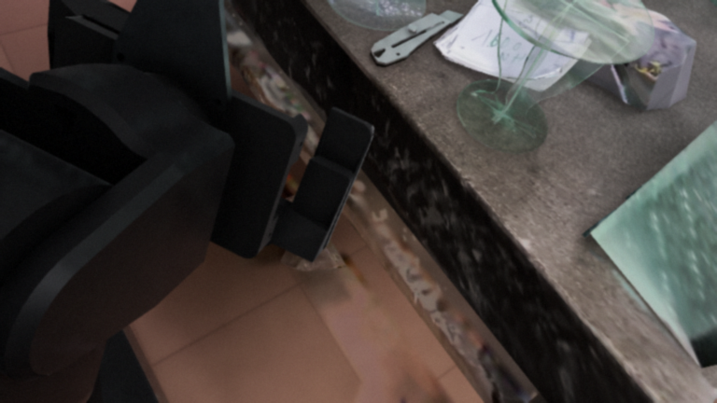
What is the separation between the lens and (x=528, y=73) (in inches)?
21.07

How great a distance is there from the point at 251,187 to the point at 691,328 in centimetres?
46.3

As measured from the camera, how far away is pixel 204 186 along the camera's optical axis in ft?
0.481

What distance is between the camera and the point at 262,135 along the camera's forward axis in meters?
0.174

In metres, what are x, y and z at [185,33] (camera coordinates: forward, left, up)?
(0.162, 0.060, 0.058)

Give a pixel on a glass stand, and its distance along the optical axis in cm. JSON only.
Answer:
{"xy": [532, 66], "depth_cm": 52.7}

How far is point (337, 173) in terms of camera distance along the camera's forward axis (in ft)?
0.646

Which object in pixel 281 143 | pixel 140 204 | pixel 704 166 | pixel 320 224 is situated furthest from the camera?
pixel 704 166

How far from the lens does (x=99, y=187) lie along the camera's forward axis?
11.2cm

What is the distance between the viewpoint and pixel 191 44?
163 mm

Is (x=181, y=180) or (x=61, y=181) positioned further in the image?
(x=181, y=180)

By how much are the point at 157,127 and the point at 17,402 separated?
0.080 metres

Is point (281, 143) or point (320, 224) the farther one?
point (320, 224)

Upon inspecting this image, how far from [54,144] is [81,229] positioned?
0.046 meters

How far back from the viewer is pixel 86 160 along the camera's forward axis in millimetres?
135

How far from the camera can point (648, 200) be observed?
429 millimetres

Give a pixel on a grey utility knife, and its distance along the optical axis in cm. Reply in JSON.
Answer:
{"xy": [420, 34], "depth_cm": 65.0}

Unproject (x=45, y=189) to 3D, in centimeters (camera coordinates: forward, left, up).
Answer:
(10.0, 6.7, 0.2)
